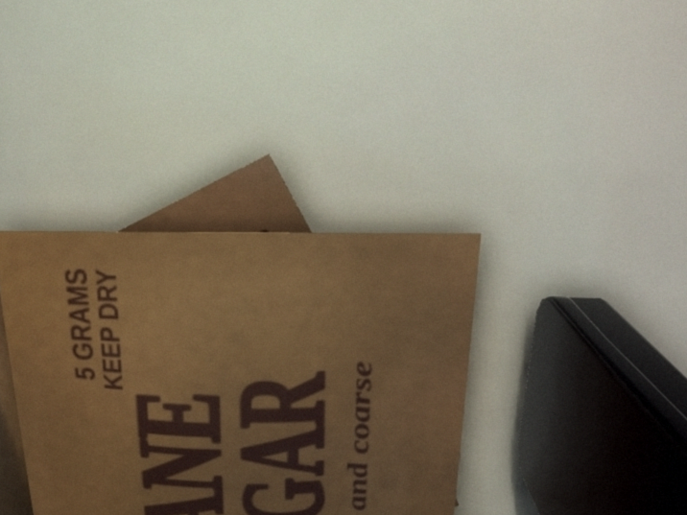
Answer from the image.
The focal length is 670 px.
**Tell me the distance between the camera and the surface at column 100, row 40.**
about 7.0 centimeters

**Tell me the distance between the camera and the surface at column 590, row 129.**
about 7.0 centimeters

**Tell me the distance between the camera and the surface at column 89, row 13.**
about 6.9 centimeters

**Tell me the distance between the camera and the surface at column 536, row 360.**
about 7.1 centimeters

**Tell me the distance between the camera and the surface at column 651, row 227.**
about 7.3 centimeters

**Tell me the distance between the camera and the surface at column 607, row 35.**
about 6.7 centimeters

